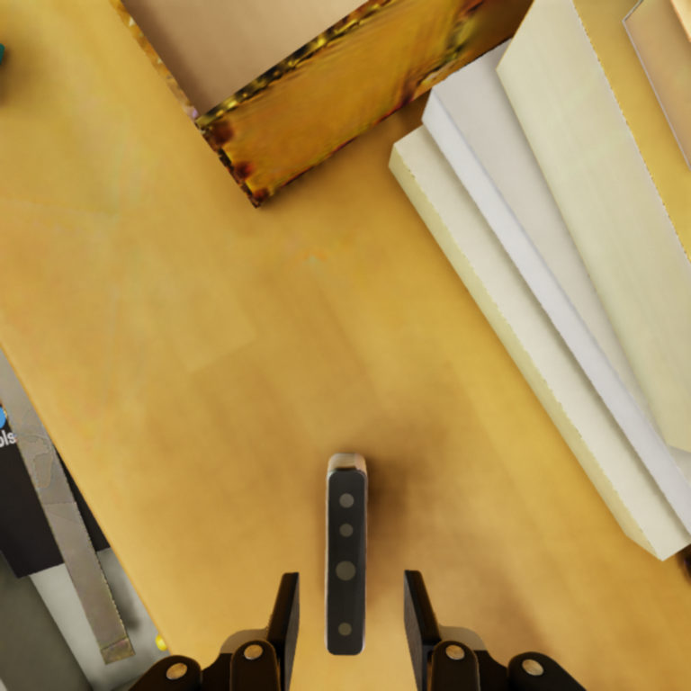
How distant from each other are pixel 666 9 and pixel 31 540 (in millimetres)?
464

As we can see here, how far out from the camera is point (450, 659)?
0.109 meters

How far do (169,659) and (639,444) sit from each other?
170mm

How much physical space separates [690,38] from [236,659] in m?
0.163

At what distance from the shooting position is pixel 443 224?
0.174 metres

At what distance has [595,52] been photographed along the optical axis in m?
0.098

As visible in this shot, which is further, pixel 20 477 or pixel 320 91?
pixel 20 477

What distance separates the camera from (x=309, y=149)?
0.175 meters

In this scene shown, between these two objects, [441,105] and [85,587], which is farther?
[85,587]

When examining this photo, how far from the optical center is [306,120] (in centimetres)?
15.1

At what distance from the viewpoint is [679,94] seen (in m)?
0.092

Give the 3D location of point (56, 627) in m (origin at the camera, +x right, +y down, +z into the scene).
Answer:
(-0.255, 0.248, 0.364)

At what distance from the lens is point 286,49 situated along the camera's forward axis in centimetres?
18.8

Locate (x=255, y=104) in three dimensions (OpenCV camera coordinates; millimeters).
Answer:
(-27, -73, 126)

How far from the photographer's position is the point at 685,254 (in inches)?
3.91

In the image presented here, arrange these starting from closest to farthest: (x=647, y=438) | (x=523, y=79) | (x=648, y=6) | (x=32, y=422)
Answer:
(x=648, y=6) < (x=523, y=79) < (x=647, y=438) < (x=32, y=422)
